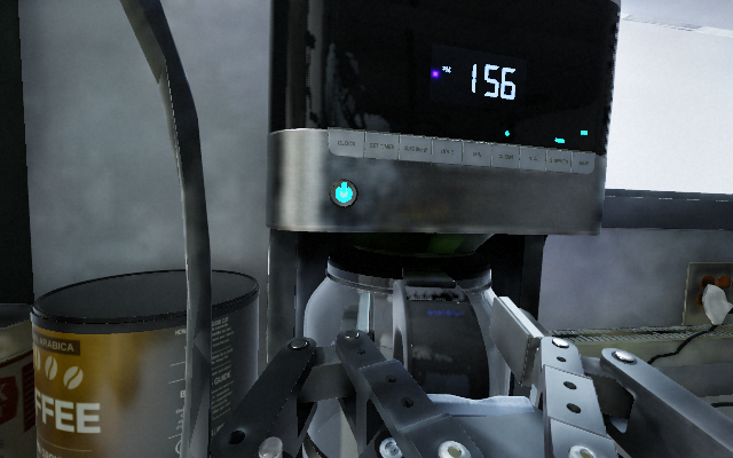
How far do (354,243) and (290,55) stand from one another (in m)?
0.117

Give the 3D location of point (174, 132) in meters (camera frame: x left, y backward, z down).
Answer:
(0.036, -0.060, -0.018)

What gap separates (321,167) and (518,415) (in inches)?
4.42

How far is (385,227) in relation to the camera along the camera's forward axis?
5.88 inches

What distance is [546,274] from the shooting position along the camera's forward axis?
61.4cm

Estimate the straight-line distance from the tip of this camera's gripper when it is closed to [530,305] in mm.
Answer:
121

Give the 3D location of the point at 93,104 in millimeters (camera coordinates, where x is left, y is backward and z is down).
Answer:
(312, -366, -142)

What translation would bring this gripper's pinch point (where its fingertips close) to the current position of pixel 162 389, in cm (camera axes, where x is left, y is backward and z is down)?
(17.2, -5.3, 6.9)

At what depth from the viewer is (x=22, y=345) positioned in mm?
234

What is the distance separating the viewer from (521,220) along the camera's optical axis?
16.7 centimetres

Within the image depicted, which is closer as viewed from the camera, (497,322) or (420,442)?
(420,442)

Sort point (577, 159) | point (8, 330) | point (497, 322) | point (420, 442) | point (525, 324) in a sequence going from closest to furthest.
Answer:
1. point (420, 442)
2. point (525, 324)
3. point (497, 322)
4. point (577, 159)
5. point (8, 330)

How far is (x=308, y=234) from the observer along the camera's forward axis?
0.261 m

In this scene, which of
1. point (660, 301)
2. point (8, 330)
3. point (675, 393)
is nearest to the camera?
point (675, 393)

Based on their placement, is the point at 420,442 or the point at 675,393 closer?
the point at 420,442

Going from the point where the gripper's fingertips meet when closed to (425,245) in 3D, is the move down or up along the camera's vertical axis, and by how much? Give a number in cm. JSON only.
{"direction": "up", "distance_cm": 3.1}

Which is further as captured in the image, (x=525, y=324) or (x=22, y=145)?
(x=22, y=145)

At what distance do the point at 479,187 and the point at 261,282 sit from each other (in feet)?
1.089

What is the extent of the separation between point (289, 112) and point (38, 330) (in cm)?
23.0

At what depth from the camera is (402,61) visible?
145 mm

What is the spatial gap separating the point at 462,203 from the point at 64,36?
0.475 metres

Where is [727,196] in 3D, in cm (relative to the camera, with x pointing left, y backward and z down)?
(-76.6, -67.9, -6.9)

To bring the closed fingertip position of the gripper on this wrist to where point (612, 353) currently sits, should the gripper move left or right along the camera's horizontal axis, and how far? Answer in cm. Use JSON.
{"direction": "right", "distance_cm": 5.1}

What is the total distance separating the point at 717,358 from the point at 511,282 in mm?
697

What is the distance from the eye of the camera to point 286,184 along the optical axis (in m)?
0.144

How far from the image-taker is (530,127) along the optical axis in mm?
164

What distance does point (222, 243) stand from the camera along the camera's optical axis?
0.403 meters
